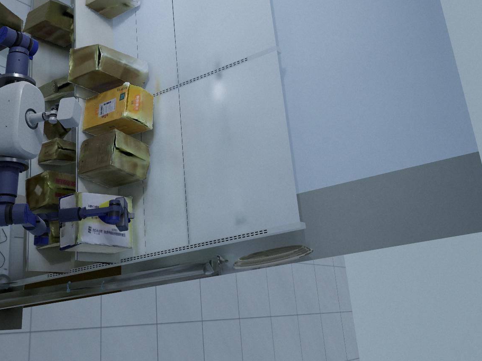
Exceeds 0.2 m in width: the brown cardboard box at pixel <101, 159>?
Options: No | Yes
Yes
